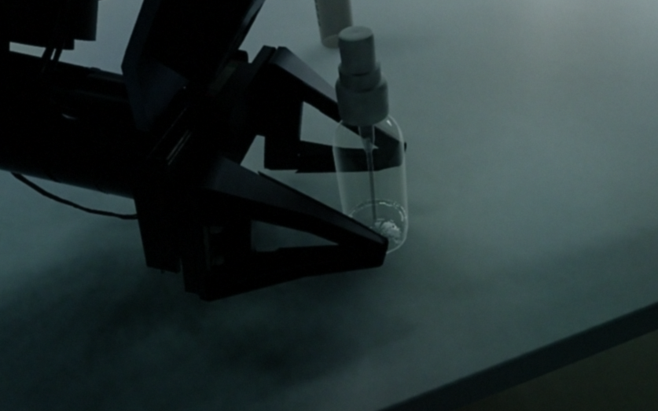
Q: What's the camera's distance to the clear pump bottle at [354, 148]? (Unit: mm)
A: 226 mm
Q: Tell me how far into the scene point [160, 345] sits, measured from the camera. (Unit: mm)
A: 249 mm
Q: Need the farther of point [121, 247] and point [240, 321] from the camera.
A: Point [121, 247]
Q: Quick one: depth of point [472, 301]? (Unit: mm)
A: 241 mm
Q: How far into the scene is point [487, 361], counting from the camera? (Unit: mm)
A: 218 mm
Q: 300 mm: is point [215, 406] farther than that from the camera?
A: No
